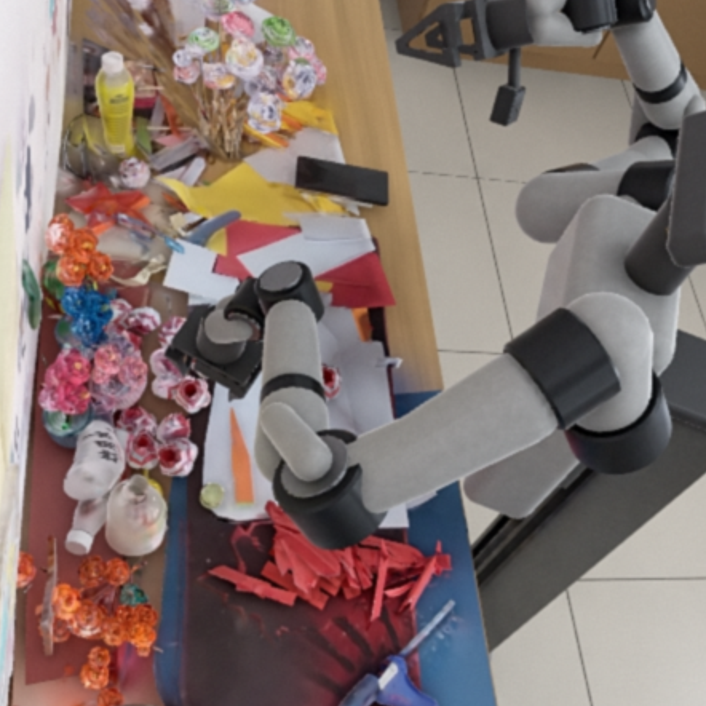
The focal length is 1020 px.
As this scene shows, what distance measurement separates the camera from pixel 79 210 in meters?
1.55

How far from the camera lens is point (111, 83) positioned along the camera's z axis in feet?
5.04

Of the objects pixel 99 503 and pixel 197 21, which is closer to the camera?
pixel 99 503

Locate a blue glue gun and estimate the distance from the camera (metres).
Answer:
(401,690), 1.246 metres

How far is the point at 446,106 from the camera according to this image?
10.064 ft

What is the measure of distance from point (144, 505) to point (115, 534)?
0.202 feet

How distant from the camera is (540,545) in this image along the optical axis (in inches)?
54.24

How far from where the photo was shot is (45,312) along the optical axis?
1464 mm

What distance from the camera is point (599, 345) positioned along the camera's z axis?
2.696 ft

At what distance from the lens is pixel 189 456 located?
1345 millimetres

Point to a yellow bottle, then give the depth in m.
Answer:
(118, 87), 1.544 m

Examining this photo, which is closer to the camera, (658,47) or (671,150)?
(658,47)

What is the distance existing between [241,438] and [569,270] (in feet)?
1.89

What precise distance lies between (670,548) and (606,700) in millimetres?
423

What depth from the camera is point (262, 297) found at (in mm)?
1073

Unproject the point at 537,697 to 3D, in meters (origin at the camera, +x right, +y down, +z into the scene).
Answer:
(0.386, 0.721, 2.151)

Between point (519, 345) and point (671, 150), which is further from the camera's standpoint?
point (671, 150)

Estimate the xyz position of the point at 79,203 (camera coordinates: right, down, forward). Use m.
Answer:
(-0.419, -0.228, 1.556)

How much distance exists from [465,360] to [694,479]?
4.663 ft
